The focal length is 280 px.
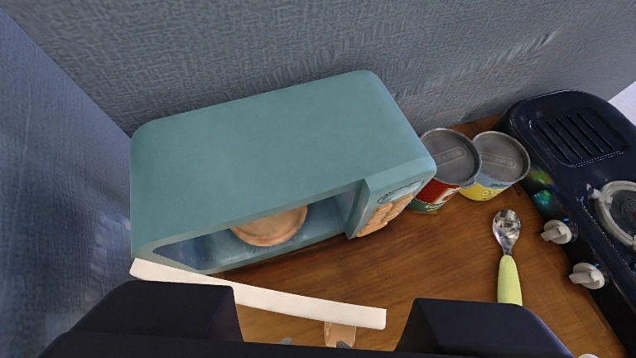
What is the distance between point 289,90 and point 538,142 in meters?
0.315

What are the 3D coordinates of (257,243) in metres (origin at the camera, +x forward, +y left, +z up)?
(0.286, 0.060, -0.065)

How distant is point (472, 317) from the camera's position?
0.144ft

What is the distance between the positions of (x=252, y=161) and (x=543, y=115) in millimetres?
379

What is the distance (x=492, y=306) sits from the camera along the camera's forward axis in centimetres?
4.6

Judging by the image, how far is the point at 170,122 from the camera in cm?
21.6

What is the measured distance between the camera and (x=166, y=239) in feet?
0.595

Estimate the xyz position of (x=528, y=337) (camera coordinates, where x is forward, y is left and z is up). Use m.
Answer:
(0.041, -0.030, -0.023)

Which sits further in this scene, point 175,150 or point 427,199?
point 427,199

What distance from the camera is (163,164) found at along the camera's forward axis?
20.0cm

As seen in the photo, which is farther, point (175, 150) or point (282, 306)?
point (175, 150)

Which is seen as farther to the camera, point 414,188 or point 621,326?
point 621,326

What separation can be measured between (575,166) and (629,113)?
1.526m

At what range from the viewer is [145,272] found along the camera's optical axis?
0.170m

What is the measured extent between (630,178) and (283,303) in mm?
419

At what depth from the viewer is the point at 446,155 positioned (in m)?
0.298

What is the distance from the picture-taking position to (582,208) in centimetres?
31.0
